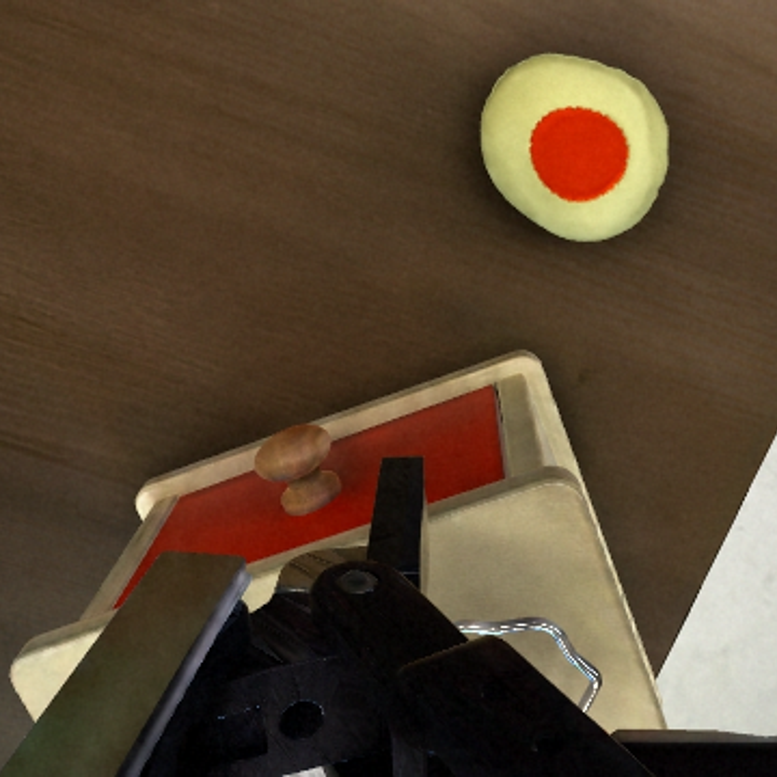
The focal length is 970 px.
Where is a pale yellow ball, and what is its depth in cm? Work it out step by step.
Position in the image: (568, 167)
Edge pixels: (481, 113), (664, 180)
Apparent size = √((664 − 481)² + (180 − 113)²) = 195 px
Actual size ≈ 5.6 cm
Depth = focal length × actual size / apparent size = 970 × 5.6 / 195 = 27.9 cm
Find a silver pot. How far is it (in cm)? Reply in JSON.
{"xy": [583, 704], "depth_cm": 20.8}
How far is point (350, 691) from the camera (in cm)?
11.4
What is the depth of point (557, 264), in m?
0.313
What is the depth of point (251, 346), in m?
0.326
